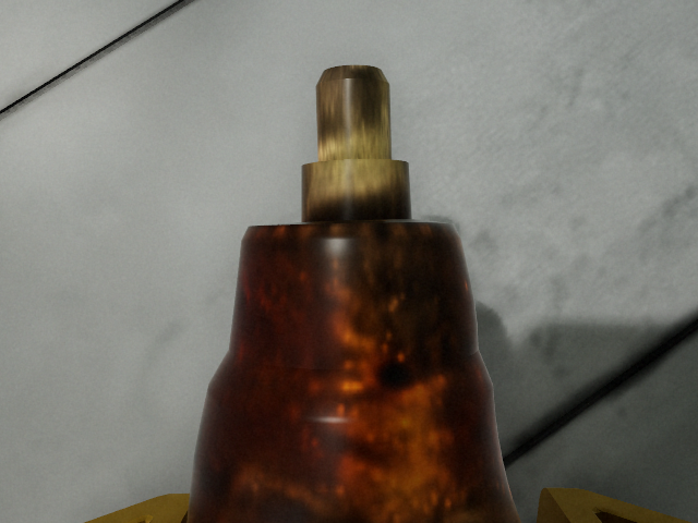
Please verify whether the lens is less than 0.1 metres from pixel column 323, row 226. True or false?
true
How much is the distance from pixel column 348, row 268 to pixel column 417, row 299? Measure in meters. Just the number.
0.007
How far is it from pixel column 323, row 226 over to pixel column 292, row 338? Measure in meters. Just the number.
0.011
Less than 0.03 metres between the lens and pixel column 447, row 301? True or false?
false
How far is pixel column 253, row 420 from me, looking through this camera? Measure in meters. Just the number.
0.063
Please tell me the depth of pixel column 348, row 268 as seen from the camera. Measure in meters. Just the number.
0.062
In this image, is pixel column 417, row 299 over 0.1 metres away from the camera? True or false?
false
Give the depth of pixel column 399, row 521 relative to the camera. Measure in meters. Just the number.
0.059
